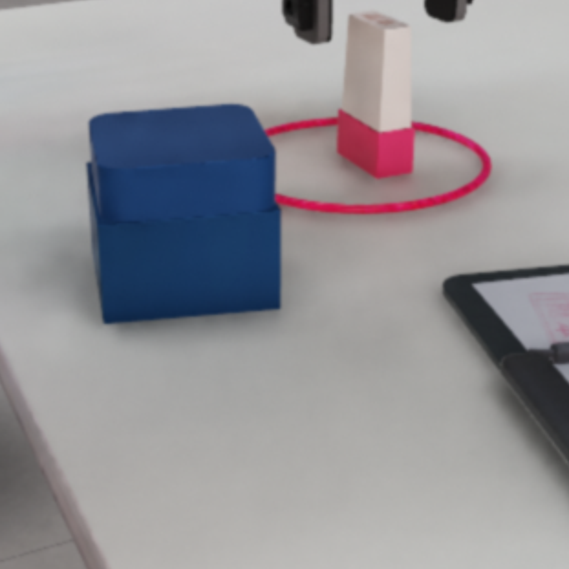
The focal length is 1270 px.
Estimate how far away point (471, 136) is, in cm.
59.1
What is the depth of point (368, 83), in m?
0.540
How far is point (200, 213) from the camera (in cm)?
42.2
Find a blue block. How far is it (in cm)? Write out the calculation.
Location: (213, 189)
Edge pixels: (90, 219), (277, 205)
Apparent span = √((277 − 90)² + (219 − 205)²) = 188 px
Physical span ≈ 6.3 cm
Distance from the camera = focal length × physical span ÷ apparent span = 1270 × 6.3 ÷ 188 = 42.6 cm
